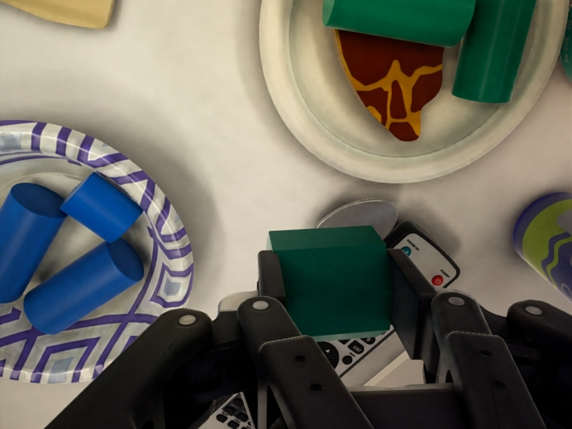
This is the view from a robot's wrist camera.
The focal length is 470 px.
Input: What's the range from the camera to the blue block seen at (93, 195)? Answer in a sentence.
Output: The estimated depth of the blue block seen at (93, 195) from the camera is 22.6 cm.
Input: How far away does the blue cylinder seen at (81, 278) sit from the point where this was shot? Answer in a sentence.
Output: Relative to the camera, the blue cylinder seen at (81, 278) sits at a depth of 25.1 cm.
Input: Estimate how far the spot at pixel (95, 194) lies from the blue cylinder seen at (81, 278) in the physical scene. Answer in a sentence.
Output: Going straight from the blue cylinder seen at (81, 278) to the spot at pixel (95, 194) covers 5.3 cm.
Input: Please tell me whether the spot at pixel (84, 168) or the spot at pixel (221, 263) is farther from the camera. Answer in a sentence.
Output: Of the spot at pixel (84, 168) and the spot at pixel (221, 263), the one with the larger depth is the spot at pixel (221, 263).
